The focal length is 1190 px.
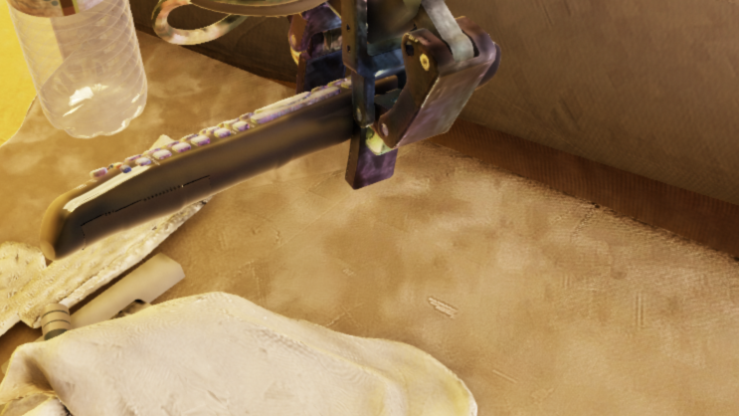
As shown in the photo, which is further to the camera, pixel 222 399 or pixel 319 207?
pixel 319 207

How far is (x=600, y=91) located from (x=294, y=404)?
21.7cm

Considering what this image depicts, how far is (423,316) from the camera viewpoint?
1.942 feet

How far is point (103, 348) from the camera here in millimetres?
482

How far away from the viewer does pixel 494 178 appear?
648mm

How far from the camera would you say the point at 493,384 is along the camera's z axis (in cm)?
56.6

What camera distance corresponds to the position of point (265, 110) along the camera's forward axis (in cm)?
49.1

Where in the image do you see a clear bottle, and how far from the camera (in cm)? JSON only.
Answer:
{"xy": [87, 46], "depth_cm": 61.6}

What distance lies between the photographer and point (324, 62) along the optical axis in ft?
1.714

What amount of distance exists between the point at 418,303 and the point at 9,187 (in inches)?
9.38

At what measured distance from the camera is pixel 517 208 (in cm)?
63.5

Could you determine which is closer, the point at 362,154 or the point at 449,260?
the point at 362,154

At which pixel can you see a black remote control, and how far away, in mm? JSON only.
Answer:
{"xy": [274, 136], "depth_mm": 478}

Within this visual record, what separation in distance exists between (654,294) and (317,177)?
0.616 feet

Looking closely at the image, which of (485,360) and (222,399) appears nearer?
(222,399)

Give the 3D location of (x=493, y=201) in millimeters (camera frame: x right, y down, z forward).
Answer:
(66, -3, 638)

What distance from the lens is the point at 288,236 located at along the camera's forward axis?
0.627m

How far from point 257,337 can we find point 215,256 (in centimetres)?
10.1

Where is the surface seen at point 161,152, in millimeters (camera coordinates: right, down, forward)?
(-82, -22, 469)
